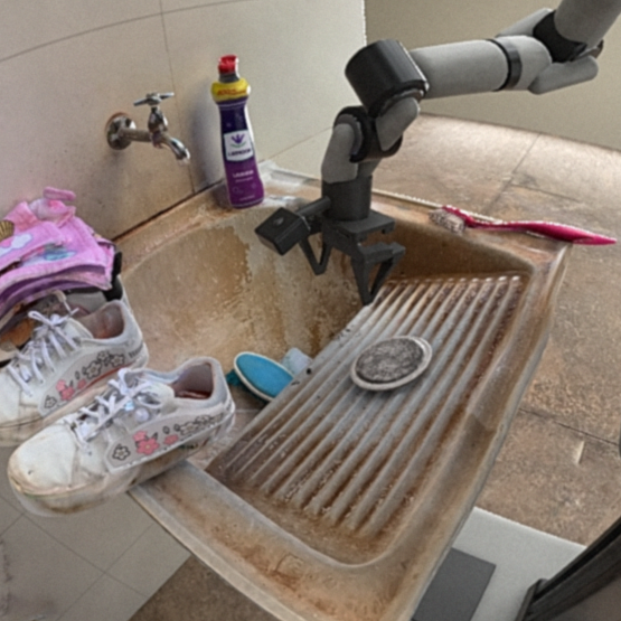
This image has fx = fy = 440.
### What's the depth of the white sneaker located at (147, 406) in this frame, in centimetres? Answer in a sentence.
The depth at the white sneaker located at (147, 406) is 30.4 centimetres.

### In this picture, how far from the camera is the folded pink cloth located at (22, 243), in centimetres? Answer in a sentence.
The depth at the folded pink cloth located at (22, 243) is 42.3 centimetres.

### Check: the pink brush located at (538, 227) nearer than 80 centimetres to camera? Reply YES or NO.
YES

